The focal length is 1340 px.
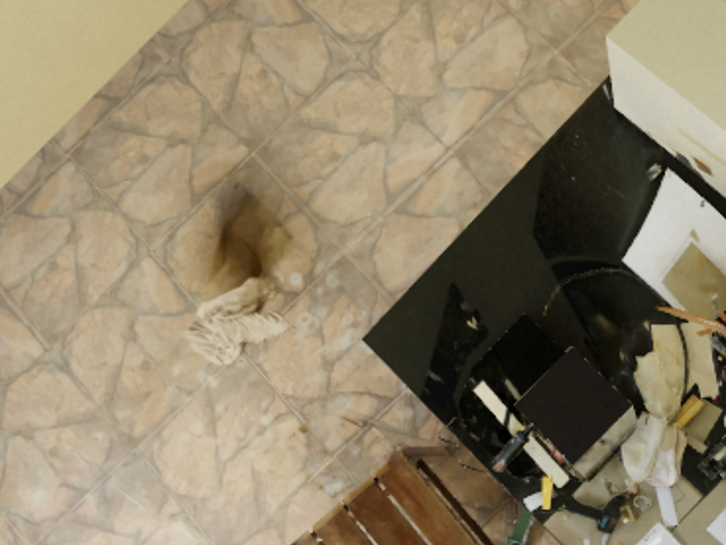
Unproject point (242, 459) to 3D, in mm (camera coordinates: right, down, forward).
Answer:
(-365, 569, 4067)

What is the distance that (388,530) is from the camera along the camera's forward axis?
348.0 centimetres

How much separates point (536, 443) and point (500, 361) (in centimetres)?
21.0

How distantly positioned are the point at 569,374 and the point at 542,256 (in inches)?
22.50

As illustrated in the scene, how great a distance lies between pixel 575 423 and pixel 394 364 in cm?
66.9

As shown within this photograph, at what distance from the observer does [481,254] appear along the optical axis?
10.529ft

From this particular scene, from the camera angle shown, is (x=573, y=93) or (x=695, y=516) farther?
(x=573, y=93)

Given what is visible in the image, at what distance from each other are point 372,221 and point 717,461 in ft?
4.936

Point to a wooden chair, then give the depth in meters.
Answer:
(400, 532), 3.472 meters

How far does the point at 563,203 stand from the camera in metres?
3.190

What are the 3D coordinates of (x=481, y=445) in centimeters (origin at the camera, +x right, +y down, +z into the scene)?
(27.7, 40.6, 311.3)

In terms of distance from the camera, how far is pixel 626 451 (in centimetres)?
292.8

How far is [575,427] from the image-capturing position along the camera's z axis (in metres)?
2.632

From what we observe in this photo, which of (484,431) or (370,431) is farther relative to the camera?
(370,431)

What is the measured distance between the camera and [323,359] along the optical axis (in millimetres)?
4076

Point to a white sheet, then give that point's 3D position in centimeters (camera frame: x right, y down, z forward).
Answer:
(681, 252), at (74.0, -4.6, 307.8)

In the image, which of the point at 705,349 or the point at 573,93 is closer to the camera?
the point at 705,349

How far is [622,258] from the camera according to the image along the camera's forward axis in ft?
10.270

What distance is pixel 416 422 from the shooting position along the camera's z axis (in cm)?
397.1
